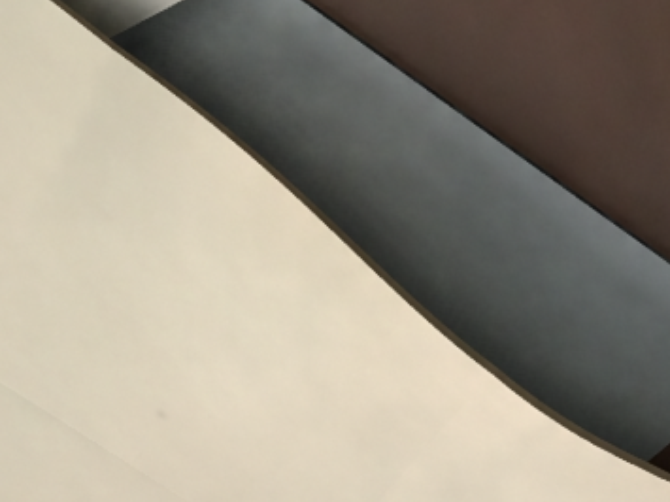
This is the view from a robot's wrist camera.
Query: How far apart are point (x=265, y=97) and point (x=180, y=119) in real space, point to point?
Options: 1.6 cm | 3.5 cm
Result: 1.6 cm
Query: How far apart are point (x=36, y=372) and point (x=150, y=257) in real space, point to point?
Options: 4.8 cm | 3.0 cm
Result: 3.0 cm
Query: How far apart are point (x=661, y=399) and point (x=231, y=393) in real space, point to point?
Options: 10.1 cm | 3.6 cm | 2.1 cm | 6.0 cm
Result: 6.0 cm
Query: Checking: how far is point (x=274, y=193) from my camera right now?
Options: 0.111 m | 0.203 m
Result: 0.203 m
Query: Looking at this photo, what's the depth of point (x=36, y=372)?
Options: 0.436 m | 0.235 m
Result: 0.235 m
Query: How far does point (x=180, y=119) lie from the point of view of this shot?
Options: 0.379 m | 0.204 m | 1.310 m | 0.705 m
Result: 0.204 m
